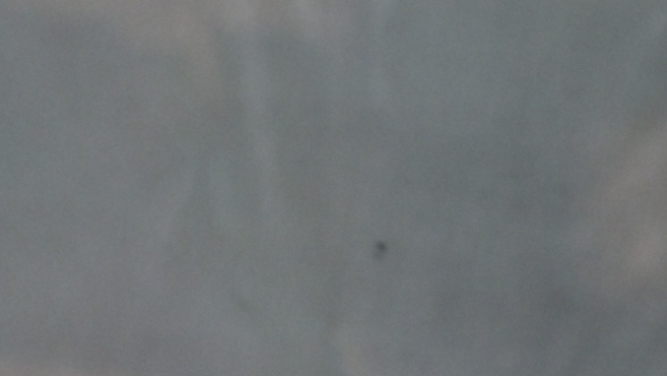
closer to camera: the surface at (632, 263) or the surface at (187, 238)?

the surface at (632, 263)

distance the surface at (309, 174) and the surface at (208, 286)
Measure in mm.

48 millimetres

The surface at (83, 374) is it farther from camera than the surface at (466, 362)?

yes

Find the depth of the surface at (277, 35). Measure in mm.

232 millimetres

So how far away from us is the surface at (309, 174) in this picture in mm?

241 millimetres

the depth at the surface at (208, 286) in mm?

261 millimetres

